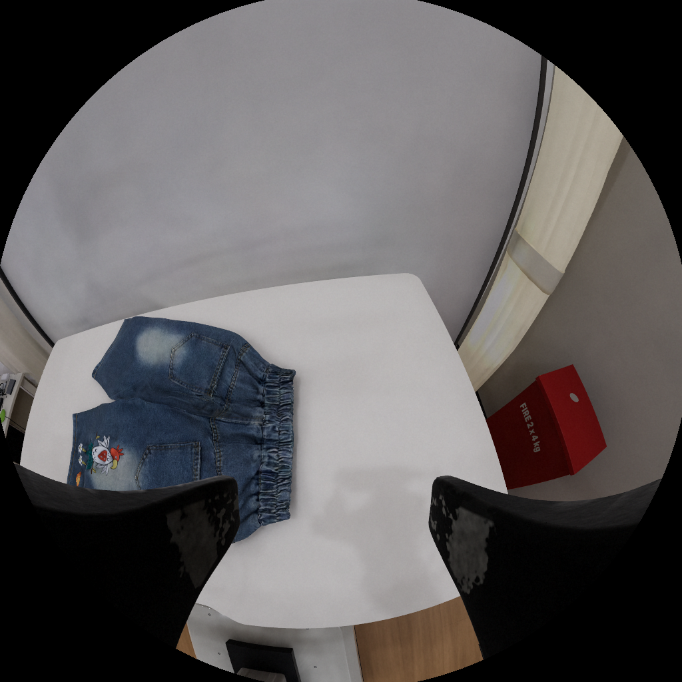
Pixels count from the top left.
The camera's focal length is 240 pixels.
[INFO] camera range to the surface at 278,482 (millimeters): 251
[INFO] the surface at 189,392 vs the surface at 258,210 closest: surface at 189,392
[INFO] the surface at 71,357 camera distance (millimeters): 381
[INFO] the surface at 353,316 z distance from camera (millimeters): 439
[INFO] the surface at 413,86 camera range (millimeters): 226
[INFO] the surface at 392,78 z-depth (millimeters): 216
